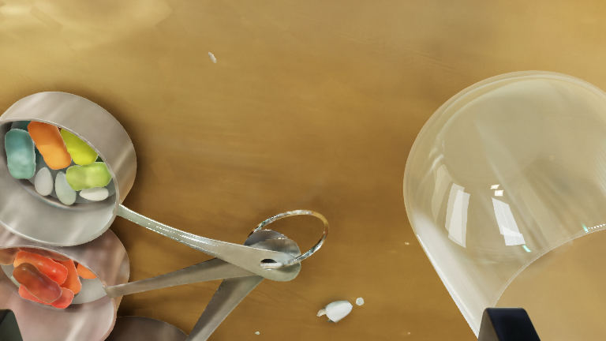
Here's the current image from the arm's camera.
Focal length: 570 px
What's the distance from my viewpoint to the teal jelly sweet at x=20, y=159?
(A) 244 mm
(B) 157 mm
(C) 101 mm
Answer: A
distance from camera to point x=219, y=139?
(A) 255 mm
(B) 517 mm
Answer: A
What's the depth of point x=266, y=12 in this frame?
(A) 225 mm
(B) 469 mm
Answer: A
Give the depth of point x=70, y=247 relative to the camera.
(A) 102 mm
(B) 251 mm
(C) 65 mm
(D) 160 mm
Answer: B
